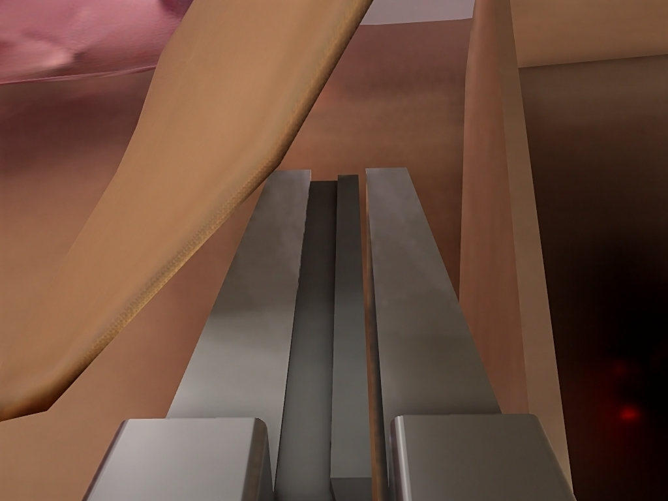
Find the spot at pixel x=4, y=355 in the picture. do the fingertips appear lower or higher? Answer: higher
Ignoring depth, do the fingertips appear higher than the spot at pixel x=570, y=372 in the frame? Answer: yes
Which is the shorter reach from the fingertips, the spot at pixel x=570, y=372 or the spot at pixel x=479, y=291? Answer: the spot at pixel x=479, y=291
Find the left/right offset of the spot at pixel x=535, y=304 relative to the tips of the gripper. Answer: 0.026 m right
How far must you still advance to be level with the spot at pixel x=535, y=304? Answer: 0.017 m
